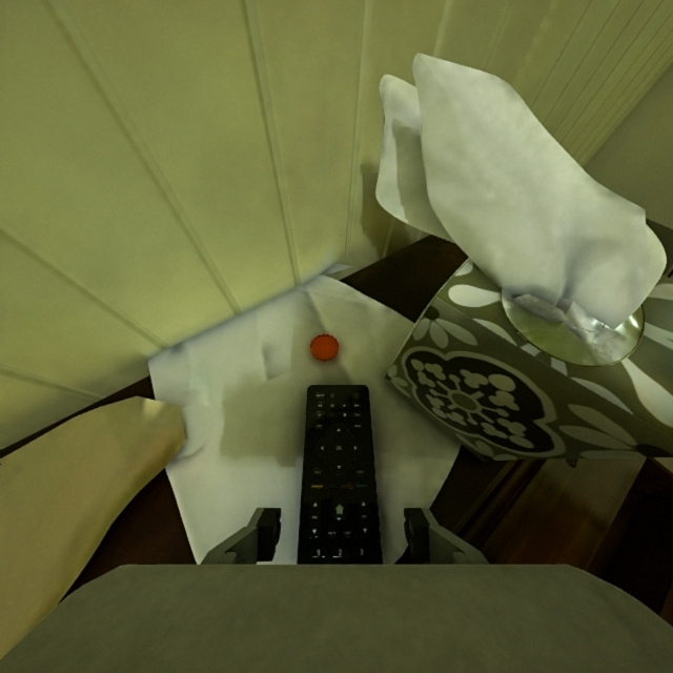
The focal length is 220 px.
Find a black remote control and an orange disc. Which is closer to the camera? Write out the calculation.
Black remote control: at (339, 539), depth ≈ 14.2 cm
Orange disc: at (321, 348), depth ≈ 23.8 cm
Comparison: 14.2 < 23.8
Closer to the camera: black remote control
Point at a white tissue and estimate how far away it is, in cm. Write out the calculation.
Pixel: (457, 175)
Edge pixels: (381, 102), (654, 286)
Size in the image = √((654 - 381)² + (286 - 102)²) = 329 px
Real size ≈ 16.3 cm
Distance = focal length × real size / size in the image = 220 × 16.3 / 329 = 10.9 cm
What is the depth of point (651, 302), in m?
0.115
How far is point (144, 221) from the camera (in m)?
0.150
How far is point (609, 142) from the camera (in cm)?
64.2
